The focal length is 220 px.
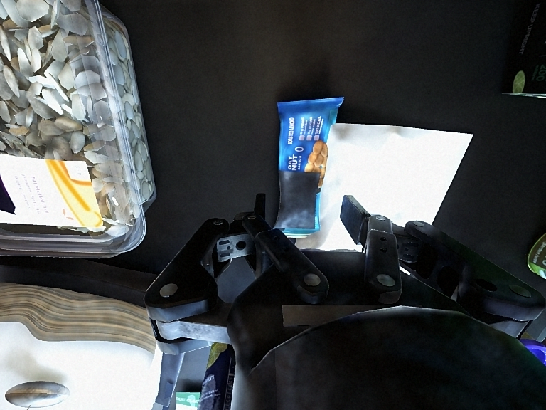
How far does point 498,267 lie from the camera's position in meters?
0.089

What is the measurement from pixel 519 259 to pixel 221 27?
405mm

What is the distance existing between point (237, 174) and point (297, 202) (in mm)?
65

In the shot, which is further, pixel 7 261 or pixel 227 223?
pixel 7 261

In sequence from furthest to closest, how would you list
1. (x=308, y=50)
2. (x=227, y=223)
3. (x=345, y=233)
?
(x=345, y=233) > (x=308, y=50) > (x=227, y=223)

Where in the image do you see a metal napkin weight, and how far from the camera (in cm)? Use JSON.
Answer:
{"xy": [45, 398], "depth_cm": 19.6}

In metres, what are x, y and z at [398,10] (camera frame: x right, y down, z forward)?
(0.094, -0.145, 0.163)

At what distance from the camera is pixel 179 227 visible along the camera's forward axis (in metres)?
0.236

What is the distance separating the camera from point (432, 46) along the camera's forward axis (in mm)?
172

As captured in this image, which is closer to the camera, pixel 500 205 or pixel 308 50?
pixel 308 50

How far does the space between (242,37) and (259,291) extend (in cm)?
18.4

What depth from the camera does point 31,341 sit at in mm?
190

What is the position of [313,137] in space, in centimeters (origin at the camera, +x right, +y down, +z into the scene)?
(3.5, -5.7, 18.7)

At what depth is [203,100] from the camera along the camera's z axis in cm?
18.5

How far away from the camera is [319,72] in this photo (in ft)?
0.585

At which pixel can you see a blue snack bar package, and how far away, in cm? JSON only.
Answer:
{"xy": [295, 208], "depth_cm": 21.6}

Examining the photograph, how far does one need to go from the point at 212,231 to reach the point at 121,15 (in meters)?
0.180

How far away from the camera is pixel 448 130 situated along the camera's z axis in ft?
0.655

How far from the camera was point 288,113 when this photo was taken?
184mm
